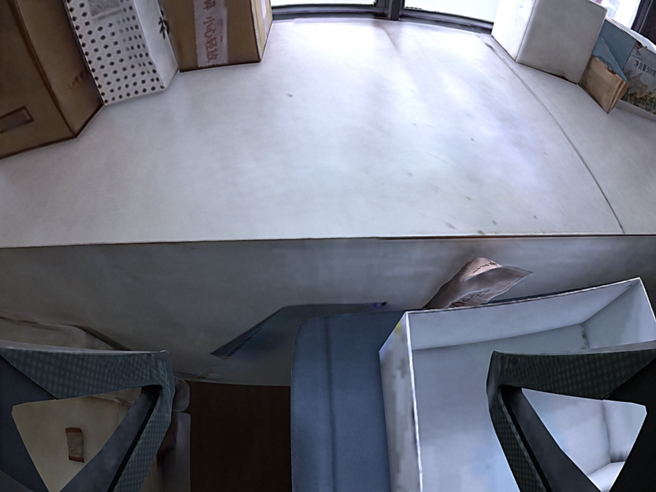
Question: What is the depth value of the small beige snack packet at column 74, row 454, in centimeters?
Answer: approximately 41.7 centimeters

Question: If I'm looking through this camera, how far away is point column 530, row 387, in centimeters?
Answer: approximately 6.1 centimeters

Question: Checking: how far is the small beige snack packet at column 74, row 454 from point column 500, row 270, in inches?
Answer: approximately 31.8 inches

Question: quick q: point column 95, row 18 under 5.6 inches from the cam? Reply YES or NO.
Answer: NO

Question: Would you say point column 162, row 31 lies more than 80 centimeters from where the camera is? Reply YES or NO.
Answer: NO

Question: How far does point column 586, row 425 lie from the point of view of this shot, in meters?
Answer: approximately 0.253 meters

